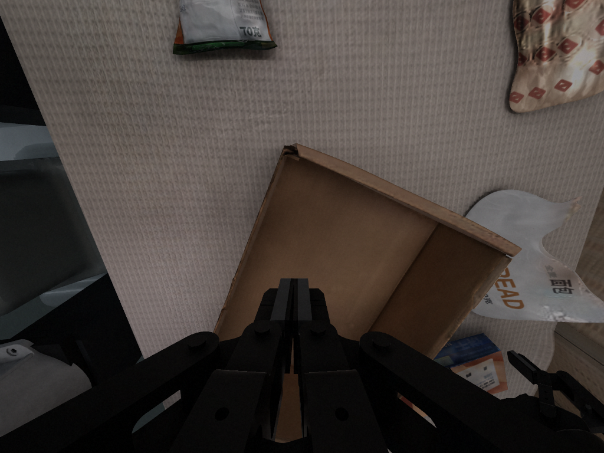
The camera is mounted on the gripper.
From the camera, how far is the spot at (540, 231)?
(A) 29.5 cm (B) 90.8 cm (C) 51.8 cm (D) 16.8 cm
A
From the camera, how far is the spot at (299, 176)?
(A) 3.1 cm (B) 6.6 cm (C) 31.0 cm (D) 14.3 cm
C
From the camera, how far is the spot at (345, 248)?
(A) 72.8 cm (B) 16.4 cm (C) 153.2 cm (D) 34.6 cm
D
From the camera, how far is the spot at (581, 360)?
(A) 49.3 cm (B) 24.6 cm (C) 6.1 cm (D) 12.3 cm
A
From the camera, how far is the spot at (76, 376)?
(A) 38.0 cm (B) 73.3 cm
A
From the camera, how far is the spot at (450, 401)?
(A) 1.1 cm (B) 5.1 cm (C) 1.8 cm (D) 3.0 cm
B
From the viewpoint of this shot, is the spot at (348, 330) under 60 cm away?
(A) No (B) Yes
B
